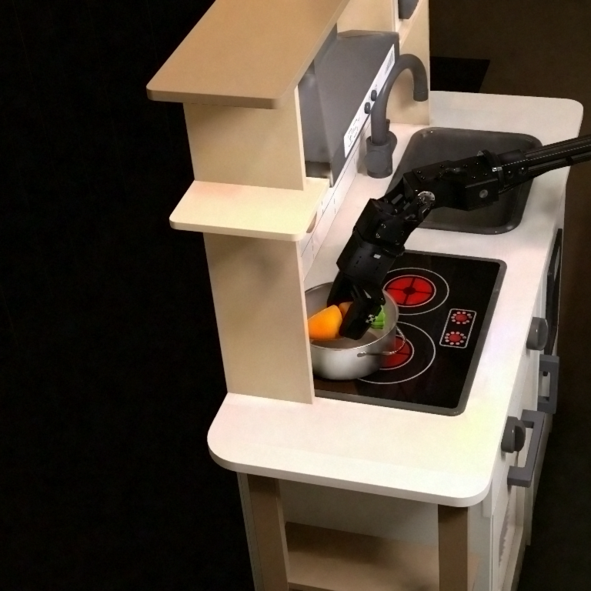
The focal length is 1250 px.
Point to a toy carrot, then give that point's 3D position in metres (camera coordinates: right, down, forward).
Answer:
(329, 316), at (0.036, 0.022, 1.313)

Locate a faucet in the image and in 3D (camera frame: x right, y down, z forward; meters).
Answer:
(381,157), at (0.112, -0.180, 1.624)

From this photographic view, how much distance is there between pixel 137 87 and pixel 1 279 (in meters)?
0.566

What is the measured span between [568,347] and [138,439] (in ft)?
2.512

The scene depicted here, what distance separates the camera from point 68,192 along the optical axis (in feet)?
8.170

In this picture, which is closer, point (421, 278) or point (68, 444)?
point (421, 278)

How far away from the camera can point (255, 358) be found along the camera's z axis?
128.8cm

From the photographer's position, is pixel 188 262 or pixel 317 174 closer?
pixel 317 174

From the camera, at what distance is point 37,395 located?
2204mm

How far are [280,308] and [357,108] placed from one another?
0.690ft

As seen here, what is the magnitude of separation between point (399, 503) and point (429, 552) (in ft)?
0.224

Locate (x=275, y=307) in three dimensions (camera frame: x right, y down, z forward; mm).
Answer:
(-19, 12, 1237)

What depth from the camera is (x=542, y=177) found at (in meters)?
1.620

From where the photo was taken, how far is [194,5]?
282.4cm

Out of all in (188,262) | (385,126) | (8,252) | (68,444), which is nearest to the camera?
(385,126)

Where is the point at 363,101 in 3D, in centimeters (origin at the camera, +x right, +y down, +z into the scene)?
(6.7, -19.2, 123.1)

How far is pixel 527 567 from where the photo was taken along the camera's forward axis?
1.812m

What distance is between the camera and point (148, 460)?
2.048 meters

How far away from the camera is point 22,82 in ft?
7.348
